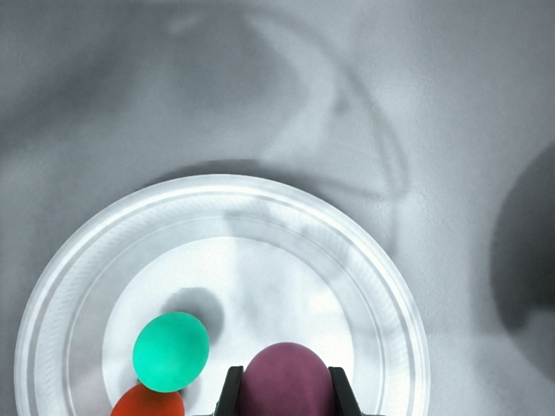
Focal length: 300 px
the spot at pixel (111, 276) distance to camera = 17.7 centimeters
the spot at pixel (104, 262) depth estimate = 17.0 centimeters
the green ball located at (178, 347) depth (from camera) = 15.1 centimeters
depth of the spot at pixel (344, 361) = 18.5 centimeters
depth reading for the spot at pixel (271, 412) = 10.7 centimeters
